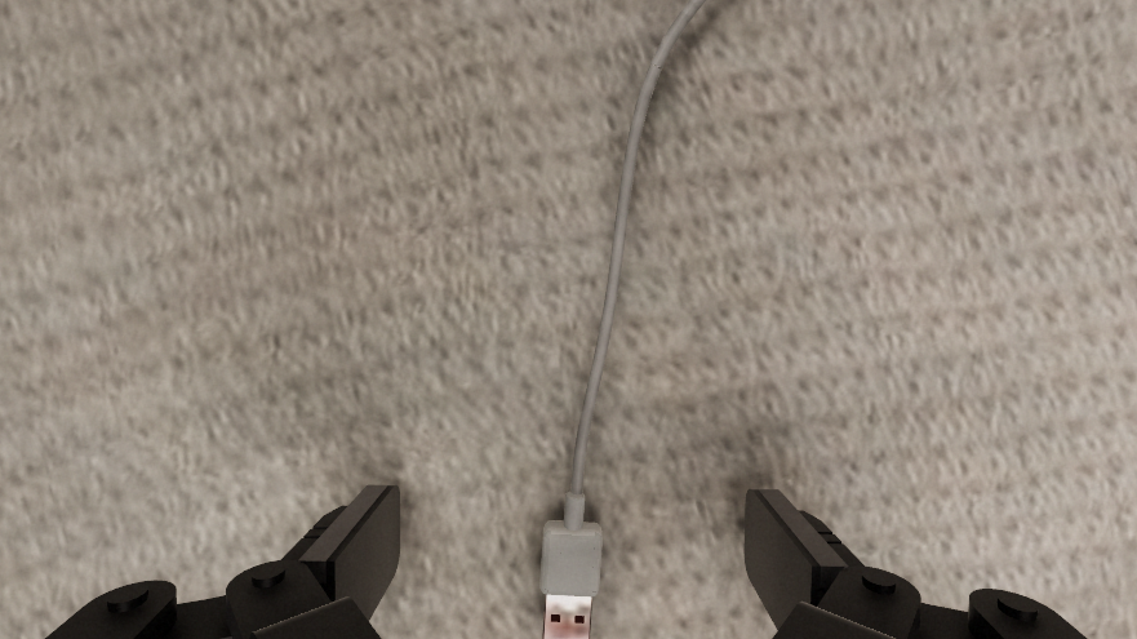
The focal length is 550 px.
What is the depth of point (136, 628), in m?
0.079
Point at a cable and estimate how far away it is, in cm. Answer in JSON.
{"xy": [636, 128], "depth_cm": 13.3}
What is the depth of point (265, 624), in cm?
8.0
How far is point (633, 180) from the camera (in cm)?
13.6
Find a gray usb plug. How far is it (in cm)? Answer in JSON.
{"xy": [577, 582], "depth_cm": 13.7}
